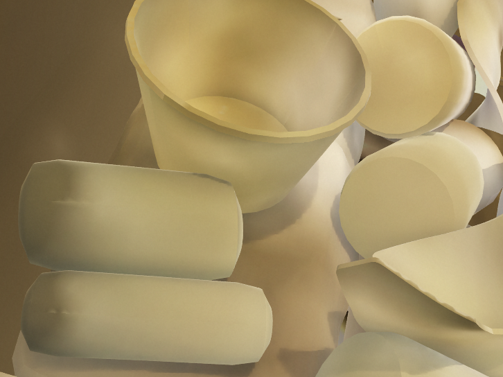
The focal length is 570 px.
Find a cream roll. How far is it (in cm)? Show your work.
Location: (82, 308)
Opposite edges: (21, 311), (272, 325)
Span in pixels = sqrt((272 - 21)^2 + (325 - 311)^2) = 251 px
Physical span: about 6.7 cm
Depth = focal length * physical span / span in pixels = 570 * 6.7 / 251 = 15.2 cm
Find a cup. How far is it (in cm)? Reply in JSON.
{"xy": [211, 83], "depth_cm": 23.1}
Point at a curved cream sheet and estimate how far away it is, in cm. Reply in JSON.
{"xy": [483, 1], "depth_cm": 29.6}
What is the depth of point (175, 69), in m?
0.216
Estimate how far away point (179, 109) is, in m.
0.161
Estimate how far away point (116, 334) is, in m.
0.153
